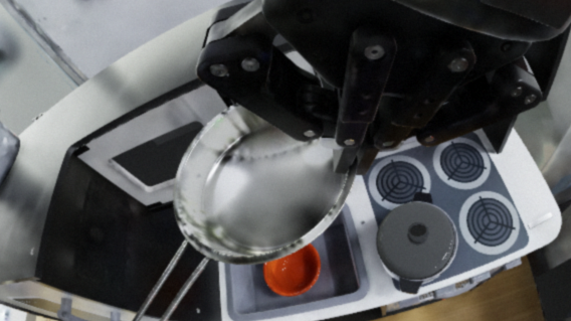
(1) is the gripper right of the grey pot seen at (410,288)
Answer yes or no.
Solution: no
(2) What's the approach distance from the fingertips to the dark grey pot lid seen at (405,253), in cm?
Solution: 24.1
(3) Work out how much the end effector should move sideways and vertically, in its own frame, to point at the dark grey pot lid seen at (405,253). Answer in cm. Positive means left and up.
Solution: [-13.0, -3.0]
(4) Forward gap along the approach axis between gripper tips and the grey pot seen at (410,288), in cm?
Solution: 25.1
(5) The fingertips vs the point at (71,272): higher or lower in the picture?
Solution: higher
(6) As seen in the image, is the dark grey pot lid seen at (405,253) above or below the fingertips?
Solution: below
